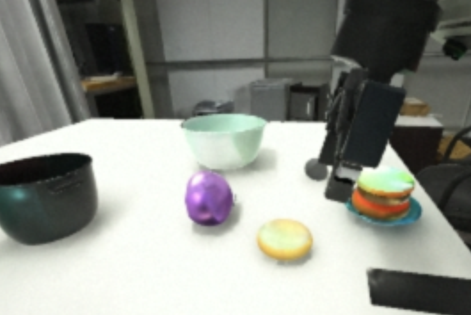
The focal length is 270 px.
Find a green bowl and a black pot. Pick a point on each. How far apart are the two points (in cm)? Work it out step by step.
Green bowl: at (217, 150), depth ≈ 47.6 cm
Black pot: at (36, 212), depth ≈ 30.7 cm
Gap in the image plane ≈ 20.1 cm
Depth gap = 47.6 − 30.7 = 16.9 cm
Distance = √(gap in the image plane² + depth gap²) = √(20.1² + 16.9²) = 26.3 cm
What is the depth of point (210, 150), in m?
0.479
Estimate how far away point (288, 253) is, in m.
0.280
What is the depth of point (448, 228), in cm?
33.2
